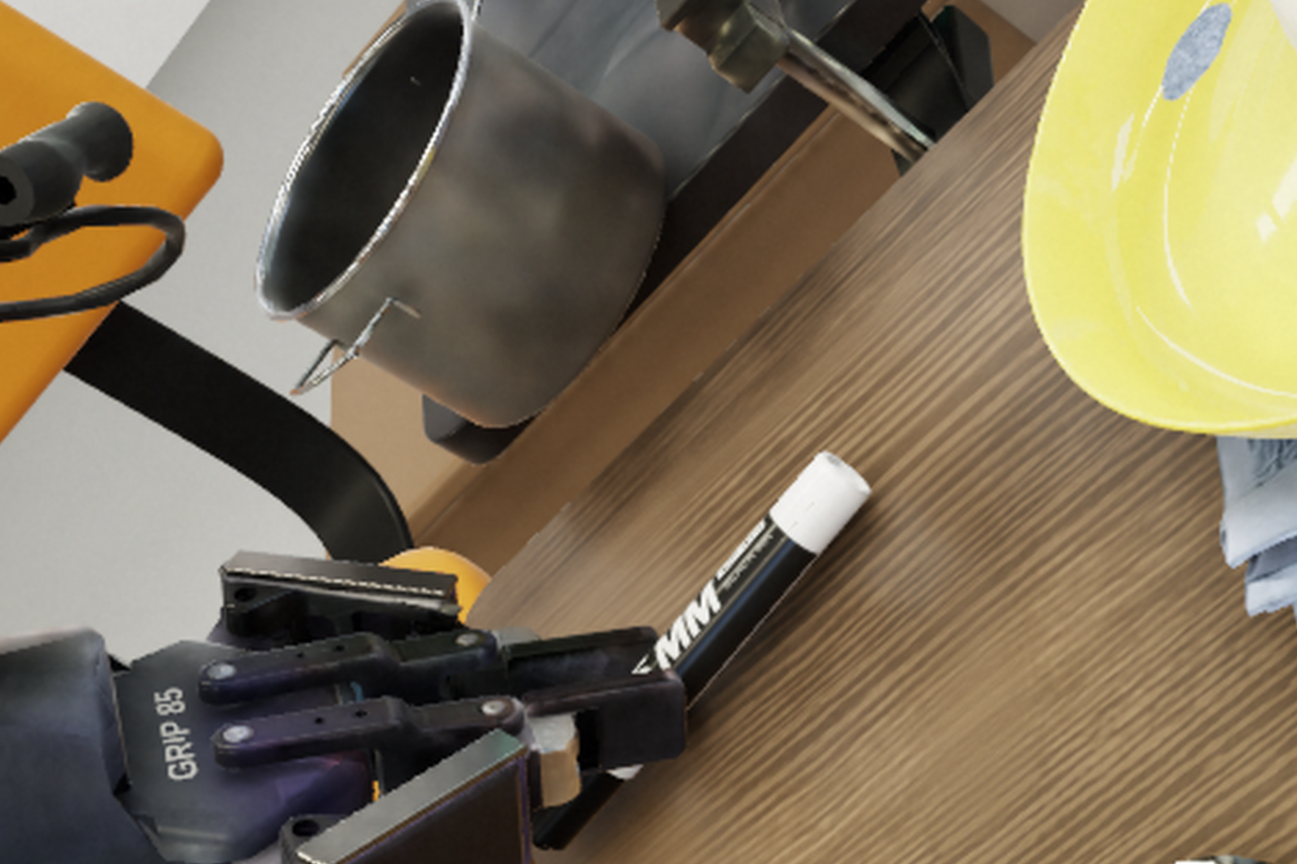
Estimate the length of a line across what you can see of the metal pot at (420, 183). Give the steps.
Actual span ≈ 10.3 cm
Edges: (298, 378), (590, 99)
Span in pixels = √((590 - 298)² + (378 - 99)²) = 404 px
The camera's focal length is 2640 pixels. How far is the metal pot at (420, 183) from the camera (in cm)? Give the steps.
Distance from the camera = focal length × actual span / span in pixels = 2640 × 10.3 / 404 = 67.3 cm
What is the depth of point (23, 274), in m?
1.44
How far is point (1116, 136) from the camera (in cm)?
51.7
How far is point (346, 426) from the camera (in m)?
2.01
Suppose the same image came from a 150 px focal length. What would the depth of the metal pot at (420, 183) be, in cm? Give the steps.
Distance from the camera = focal length × actual span / span in pixels = 150 × 10.3 / 404 = 3.8 cm
